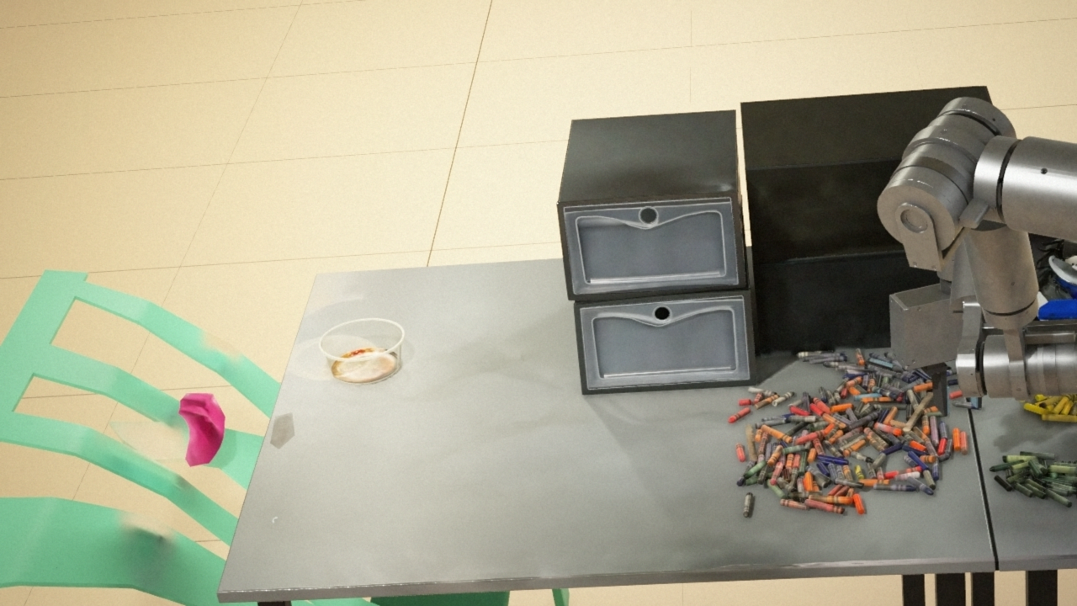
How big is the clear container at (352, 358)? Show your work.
True size ≈ 10.8 cm
Edge pixels: (325, 356), (401, 346)
Apparent size = √((401 - 325)² + (356 - 346)²) = 77 px
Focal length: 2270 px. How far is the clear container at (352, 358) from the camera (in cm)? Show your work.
Depth = focal length · true size / apparent size = 2270 · 10.8 / 77 = 318.4 cm
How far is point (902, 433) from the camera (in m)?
2.907
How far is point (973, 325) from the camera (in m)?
2.519
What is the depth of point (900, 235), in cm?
225.3
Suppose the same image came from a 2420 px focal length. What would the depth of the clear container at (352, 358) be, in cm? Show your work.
Depth = focal length · true size / apparent size = 2420 · 10.8 / 77 = 339.4 cm
